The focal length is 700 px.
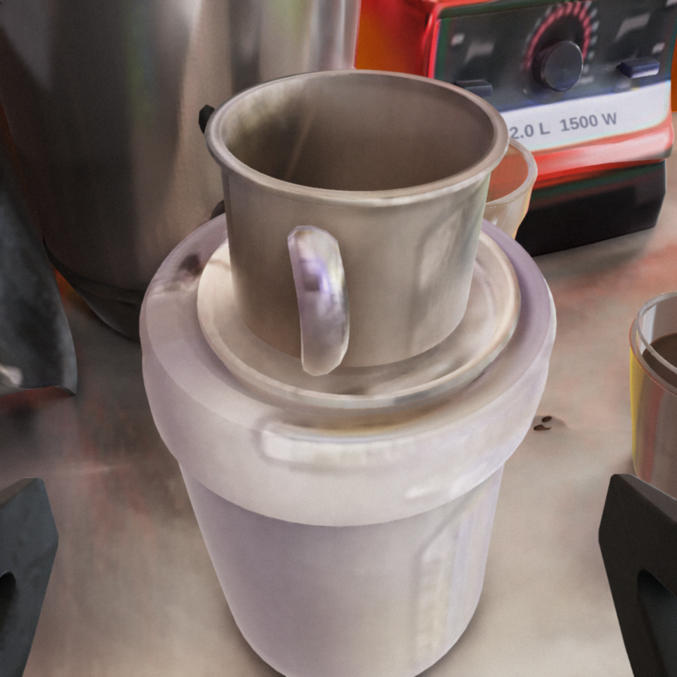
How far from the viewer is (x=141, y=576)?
305 mm

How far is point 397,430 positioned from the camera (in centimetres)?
17.4

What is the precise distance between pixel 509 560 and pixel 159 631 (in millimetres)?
151

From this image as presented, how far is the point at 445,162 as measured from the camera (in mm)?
205

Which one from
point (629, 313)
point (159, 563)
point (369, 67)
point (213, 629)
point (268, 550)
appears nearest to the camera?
point (268, 550)

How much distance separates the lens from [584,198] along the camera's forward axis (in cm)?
46.6

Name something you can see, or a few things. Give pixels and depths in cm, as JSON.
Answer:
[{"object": "lilac lid", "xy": [492, 421], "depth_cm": 18.2}, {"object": "metallic container", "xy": [359, 324], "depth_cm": 17.2}]

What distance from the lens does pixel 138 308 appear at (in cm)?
39.7

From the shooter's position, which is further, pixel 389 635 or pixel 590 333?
pixel 590 333

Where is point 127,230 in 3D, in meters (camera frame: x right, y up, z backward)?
(-0.114, 0.058, -0.378)

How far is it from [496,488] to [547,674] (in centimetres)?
9.1

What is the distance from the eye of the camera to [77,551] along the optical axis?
0.315 m

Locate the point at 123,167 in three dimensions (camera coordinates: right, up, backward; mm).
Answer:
(-108, 86, -352)

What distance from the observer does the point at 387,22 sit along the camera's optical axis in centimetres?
43.4

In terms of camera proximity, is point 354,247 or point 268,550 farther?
point 268,550

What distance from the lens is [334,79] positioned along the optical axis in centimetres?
20.4

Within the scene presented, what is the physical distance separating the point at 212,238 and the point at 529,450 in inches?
7.99
